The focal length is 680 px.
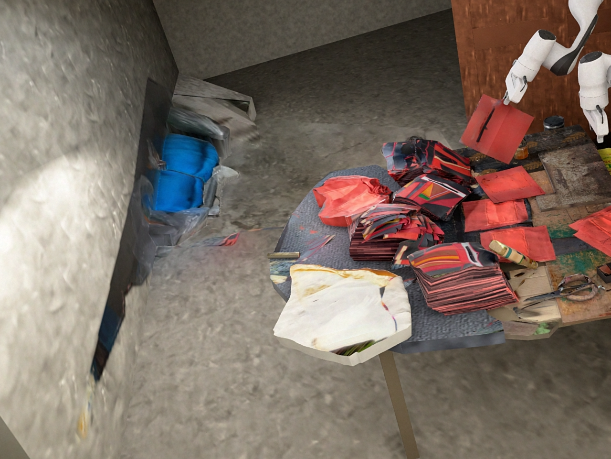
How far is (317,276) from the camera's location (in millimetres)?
2512

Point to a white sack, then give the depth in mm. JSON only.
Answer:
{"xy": [375, 322], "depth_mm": 2203}

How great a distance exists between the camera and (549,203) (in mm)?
2624

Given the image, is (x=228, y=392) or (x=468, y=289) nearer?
(x=468, y=289)

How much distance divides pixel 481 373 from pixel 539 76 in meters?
1.789

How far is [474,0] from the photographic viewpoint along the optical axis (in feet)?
12.209

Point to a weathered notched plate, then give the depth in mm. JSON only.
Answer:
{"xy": [582, 183], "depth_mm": 2672}

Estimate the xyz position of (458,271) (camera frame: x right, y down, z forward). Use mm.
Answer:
(491, 134, 2186)

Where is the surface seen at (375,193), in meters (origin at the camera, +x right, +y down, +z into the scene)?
(0.302, -0.153, 2.936)

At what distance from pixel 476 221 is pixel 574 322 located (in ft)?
2.176

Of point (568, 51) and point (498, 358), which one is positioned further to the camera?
point (498, 358)

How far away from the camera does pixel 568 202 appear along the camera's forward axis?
259.4 cm

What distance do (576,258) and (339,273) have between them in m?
0.823

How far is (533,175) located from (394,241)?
2.424 feet

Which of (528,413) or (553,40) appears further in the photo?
(528,413)

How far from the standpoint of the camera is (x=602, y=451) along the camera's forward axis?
8.343 feet

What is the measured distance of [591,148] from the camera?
9.364 feet

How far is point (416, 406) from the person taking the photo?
2.963 metres

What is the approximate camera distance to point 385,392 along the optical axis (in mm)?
3075
